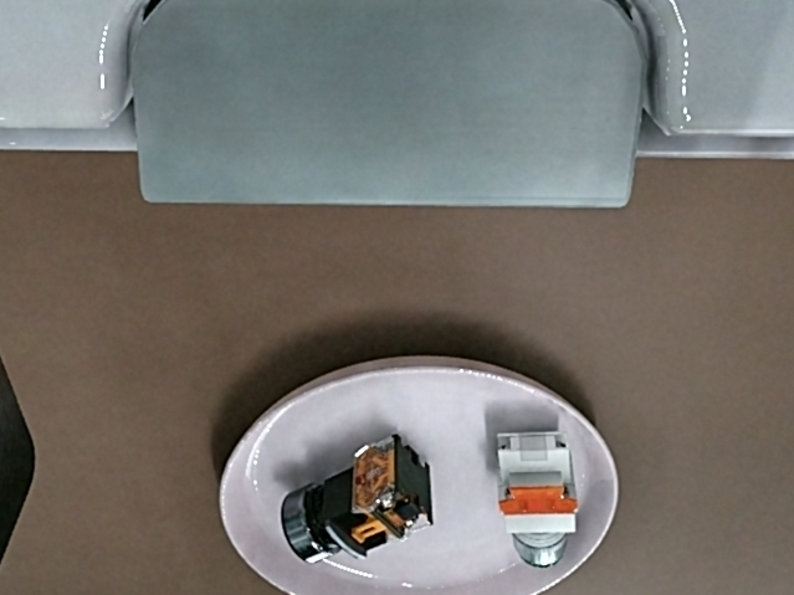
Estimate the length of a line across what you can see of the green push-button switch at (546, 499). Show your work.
True size ≈ 3.4 cm
Endpoints: (498, 501), (576, 498)
Apparent size = sqrt((576 - 498)^2 + (501 - 498)^2) = 78 px
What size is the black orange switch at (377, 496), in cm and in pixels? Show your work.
True size ≈ 7.4 cm
Endpoints: (289, 545), (429, 468)
Apparent size = sqrt((429 - 289)^2 + (545 - 468)^2) = 160 px
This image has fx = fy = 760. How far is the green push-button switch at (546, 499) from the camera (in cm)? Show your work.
Distance from the camera = focal length * true size / apparent size = 760 * 3.4 / 78 = 33.1 cm
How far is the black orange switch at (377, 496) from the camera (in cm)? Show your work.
Distance from the camera = focal length * true size / apparent size = 760 * 7.4 / 160 = 35.1 cm
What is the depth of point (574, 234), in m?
0.30
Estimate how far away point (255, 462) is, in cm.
36.3
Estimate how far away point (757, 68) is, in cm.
9.1
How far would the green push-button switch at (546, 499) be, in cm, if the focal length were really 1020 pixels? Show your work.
Distance from the camera = focal length * true size / apparent size = 1020 * 3.4 / 78 = 44.5 cm
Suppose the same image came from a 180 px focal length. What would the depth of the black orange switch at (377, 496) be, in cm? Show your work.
Distance from the camera = focal length * true size / apparent size = 180 * 7.4 / 160 = 8.3 cm
